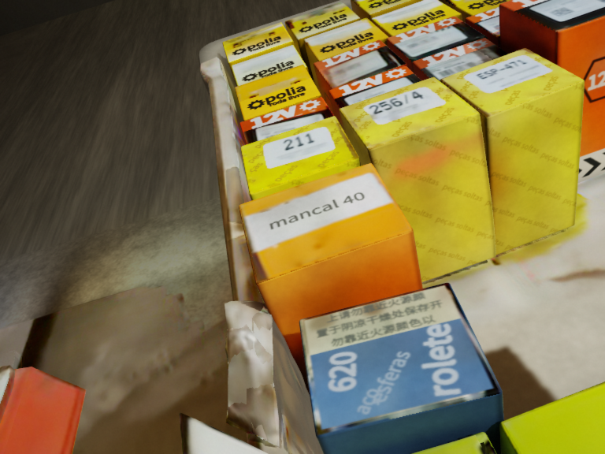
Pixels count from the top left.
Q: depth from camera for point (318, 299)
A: 221 mm
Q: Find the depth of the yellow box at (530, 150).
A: 293 mm
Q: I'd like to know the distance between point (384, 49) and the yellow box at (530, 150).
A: 150 mm
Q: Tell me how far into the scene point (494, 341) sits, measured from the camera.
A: 291 mm
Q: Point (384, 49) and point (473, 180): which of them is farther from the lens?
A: point (384, 49)
